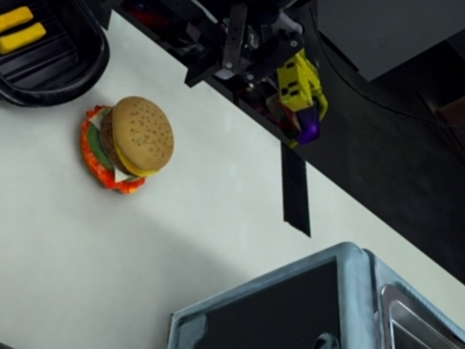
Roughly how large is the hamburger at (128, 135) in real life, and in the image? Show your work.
True size ~ 8.0 cm
Opposite edges: (88, 169), (160, 109)
Size in the image = sqrt((160 - 88)**2 + (169 - 109)**2) = 94 px
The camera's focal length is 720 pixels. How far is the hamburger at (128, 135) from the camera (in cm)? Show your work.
Depth = focal length * true size / size in the image = 720 * 8.0 / 94 = 61.3 cm
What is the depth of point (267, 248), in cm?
75.8
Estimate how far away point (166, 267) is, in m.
0.631
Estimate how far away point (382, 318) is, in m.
0.456
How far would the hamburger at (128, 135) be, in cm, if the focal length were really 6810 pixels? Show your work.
Depth = focal length * true size / size in the image = 6810 * 8.0 / 94 = 579.6 cm
